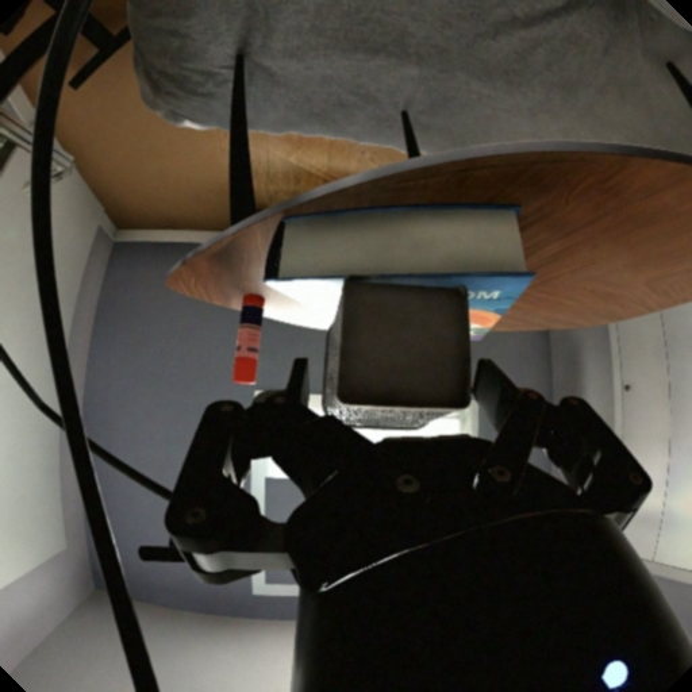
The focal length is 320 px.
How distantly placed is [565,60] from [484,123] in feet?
0.79

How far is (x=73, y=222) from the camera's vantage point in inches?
48.04

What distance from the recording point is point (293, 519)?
69mm

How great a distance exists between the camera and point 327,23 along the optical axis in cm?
34.7

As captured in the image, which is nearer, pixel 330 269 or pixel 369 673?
pixel 369 673

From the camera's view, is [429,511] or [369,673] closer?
[369,673]

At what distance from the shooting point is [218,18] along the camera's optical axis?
0.32 metres

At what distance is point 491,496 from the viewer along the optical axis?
0.227 ft

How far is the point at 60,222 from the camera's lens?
1103 millimetres

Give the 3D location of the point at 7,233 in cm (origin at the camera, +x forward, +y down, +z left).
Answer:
(74.7, -46.2, 138.7)

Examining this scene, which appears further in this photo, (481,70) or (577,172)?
(481,70)

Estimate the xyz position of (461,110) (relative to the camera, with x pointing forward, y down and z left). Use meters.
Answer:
(0.515, -0.484, -0.237)

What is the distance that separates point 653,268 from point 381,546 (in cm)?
33.1

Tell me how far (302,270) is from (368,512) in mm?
160

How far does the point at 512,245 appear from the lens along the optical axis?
0.17 metres

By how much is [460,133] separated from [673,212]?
592mm

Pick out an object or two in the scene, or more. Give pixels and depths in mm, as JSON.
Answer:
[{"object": "glue stick", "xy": [249, 352], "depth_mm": 360}, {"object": "blue colourful book", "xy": [473, 258], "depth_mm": 174}, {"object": "mesh pencil holder", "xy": [426, 343], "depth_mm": 180}]

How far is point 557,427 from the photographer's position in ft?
0.36
